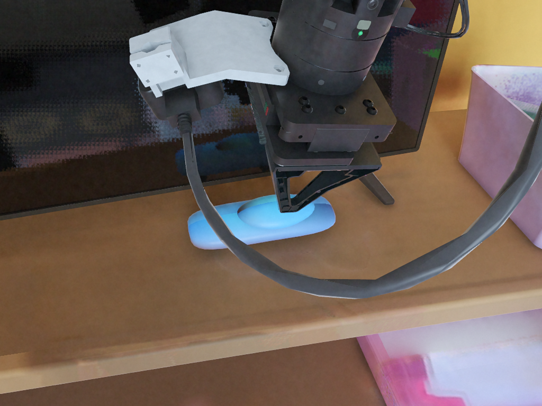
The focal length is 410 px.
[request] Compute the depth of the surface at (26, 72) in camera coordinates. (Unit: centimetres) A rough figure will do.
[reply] 28
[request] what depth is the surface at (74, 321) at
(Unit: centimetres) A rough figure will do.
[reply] 30
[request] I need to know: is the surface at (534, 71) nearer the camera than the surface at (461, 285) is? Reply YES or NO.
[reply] NO
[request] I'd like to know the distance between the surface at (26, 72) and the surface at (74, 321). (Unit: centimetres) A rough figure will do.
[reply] 18
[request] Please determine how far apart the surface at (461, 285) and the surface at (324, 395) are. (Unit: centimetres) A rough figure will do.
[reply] 18
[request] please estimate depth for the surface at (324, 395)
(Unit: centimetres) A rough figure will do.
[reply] 41
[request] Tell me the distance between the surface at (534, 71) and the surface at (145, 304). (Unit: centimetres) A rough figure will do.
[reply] 44
